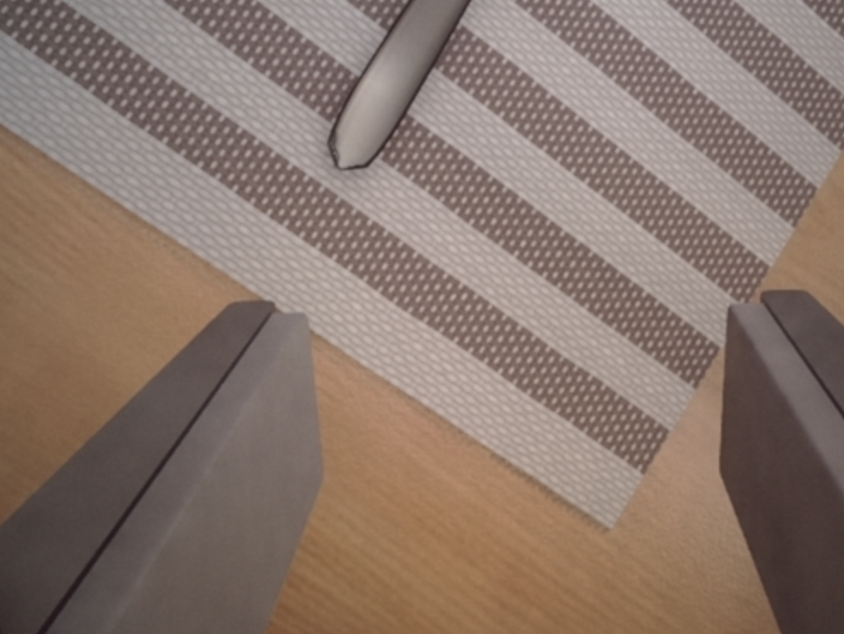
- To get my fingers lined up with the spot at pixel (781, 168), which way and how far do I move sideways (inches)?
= right 2.4
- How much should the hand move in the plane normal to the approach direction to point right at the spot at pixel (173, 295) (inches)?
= left 2.7, down 0.9
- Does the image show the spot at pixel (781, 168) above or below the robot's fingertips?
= above
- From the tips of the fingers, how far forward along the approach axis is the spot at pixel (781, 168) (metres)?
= 0.141
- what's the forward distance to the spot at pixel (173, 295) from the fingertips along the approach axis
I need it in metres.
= 0.095
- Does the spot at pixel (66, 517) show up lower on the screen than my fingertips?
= yes
